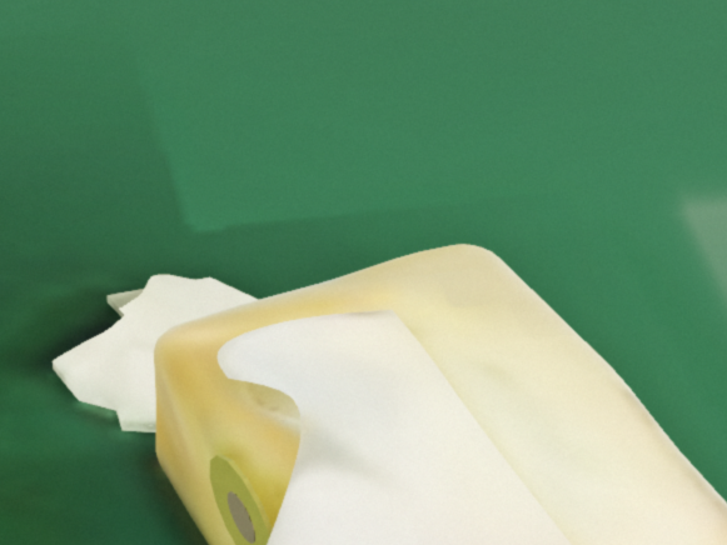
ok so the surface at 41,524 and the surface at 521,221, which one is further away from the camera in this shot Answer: the surface at 521,221
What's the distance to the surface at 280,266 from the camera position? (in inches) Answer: 27.0 inches
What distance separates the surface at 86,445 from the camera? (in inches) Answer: 24.2 inches
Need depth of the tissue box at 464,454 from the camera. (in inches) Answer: 21.2 inches
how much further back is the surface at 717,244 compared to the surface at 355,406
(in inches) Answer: 6.4 inches
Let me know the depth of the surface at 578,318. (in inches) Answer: 26.4 inches
